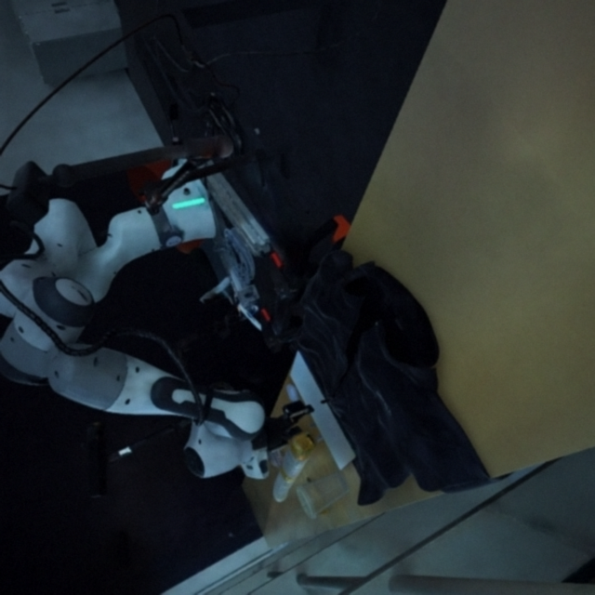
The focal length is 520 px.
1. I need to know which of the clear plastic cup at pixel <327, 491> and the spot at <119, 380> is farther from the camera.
The clear plastic cup at pixel <327, 491>
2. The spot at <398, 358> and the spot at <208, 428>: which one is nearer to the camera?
The spot at <398, 358>
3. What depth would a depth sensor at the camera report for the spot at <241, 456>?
About 1135mm
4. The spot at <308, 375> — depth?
About 1340mm
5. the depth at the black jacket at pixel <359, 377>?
About 1033mm
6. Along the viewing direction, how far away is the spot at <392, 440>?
About 979mm
